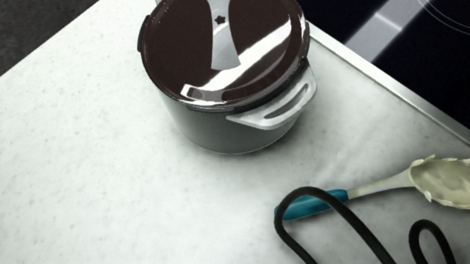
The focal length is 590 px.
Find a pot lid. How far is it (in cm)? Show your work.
Location: (232, 58)
Endpoints: (142, 40), (307, 40)
Span in pixels = 307 - 142 = 165 px
Actual span ≈ 11.2 cm
Depth = focal length * actual span / span in pixels = 590 * 11.2 / 165 = 40.0 cm
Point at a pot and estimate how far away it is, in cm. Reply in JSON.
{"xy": [223, 135], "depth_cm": 40.3}
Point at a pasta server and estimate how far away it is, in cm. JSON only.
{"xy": [455, 186], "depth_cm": 40.8}
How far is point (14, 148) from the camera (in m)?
0.452
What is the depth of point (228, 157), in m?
0.436
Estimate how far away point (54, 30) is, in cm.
163.9
